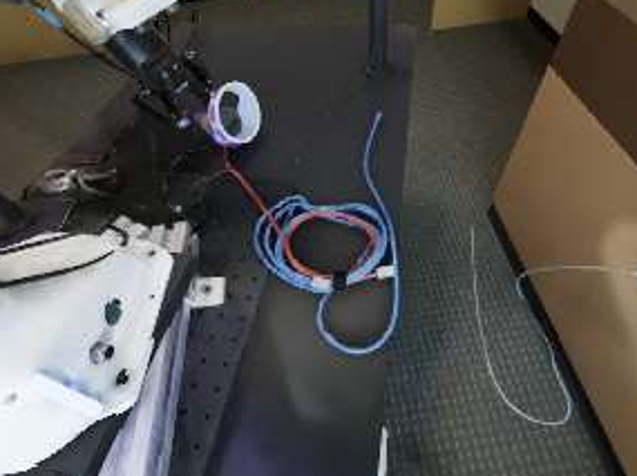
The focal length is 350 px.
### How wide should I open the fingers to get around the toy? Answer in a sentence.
To grasp the toy, the gripper must open about 9.2 centimeters.

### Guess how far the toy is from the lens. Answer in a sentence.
The camera sees the toy at a depth of 57.9 centimeters.

